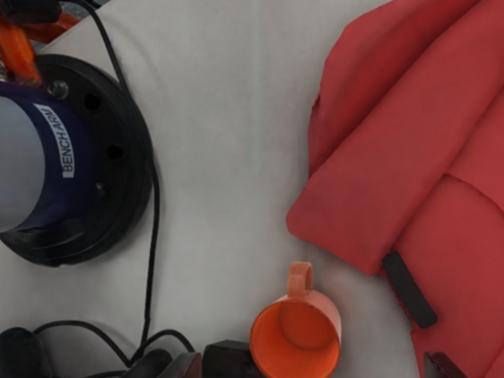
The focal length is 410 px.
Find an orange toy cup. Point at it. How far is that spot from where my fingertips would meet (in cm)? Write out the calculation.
Where the fingertips would meet: at (310, 371), depth ≈ 14.4 cm
Orange toy cup: at (299, 347), depth ≈ 29.4 cm
Forward = object depth − fingertip depth = 29.4 − 14.4 = 15.0 cm
Right of the fingertips ≈ -0.8 cm
Down from the fingertips ≈ 4.8 cm
Total distance = √(forward² + right² + down²) = √(15.0² + (-0.8)² + 4.8²) = 15.8 cm
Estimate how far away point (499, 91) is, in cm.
24.2
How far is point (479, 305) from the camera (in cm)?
25.9
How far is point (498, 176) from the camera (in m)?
0.250
